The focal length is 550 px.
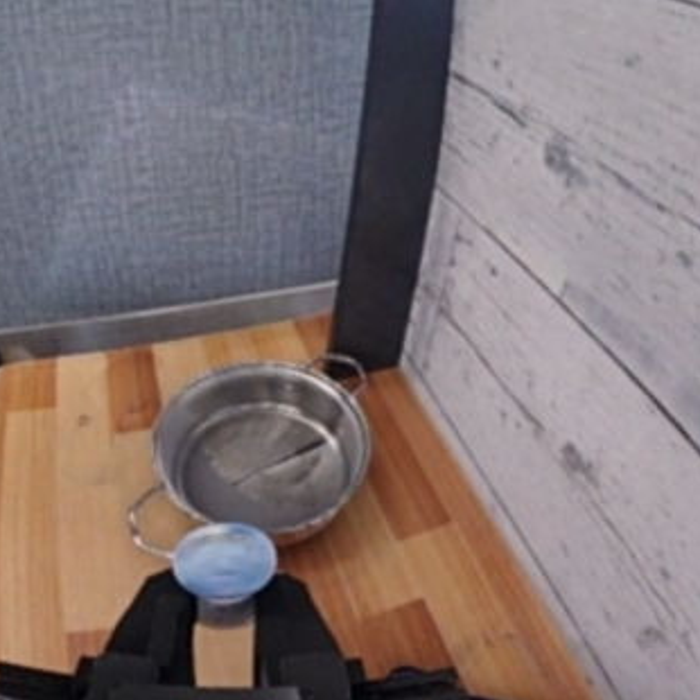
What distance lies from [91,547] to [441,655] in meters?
0.16

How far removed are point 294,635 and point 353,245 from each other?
0.18 metres

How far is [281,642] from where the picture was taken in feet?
0.35

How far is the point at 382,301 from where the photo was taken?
11.15 inches

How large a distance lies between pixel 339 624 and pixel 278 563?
0.04m

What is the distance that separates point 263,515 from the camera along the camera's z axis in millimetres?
247

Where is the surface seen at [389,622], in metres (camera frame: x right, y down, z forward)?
(0.021, 0.117, 0.217)

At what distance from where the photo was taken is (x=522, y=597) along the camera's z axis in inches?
8.96

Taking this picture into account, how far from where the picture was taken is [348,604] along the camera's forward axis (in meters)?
0.22

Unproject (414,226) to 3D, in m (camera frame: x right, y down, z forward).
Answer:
(0.031, -0.058, 0.256)

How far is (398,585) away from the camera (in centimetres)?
23.0

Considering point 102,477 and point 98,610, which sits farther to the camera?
point 102,477

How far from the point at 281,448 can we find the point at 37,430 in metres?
0.13

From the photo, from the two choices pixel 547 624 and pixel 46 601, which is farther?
pixel 547 624

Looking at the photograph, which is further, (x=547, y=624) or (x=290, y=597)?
(x=547, y=624)

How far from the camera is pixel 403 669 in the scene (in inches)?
7.60

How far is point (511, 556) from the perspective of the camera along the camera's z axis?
0.796 feet
